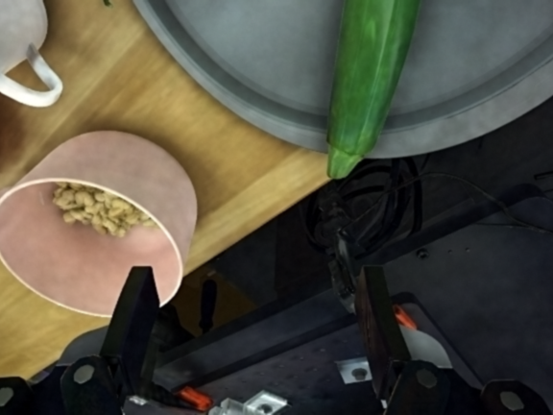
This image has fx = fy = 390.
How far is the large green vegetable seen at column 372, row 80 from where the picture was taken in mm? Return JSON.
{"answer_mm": 228}
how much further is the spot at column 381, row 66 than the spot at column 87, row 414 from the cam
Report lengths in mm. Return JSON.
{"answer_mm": 134}
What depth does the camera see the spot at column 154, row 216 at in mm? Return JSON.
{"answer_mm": 232}
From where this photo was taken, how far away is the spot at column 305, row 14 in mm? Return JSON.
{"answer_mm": 246}
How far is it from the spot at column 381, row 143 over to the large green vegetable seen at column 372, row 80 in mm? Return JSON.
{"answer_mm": 69}
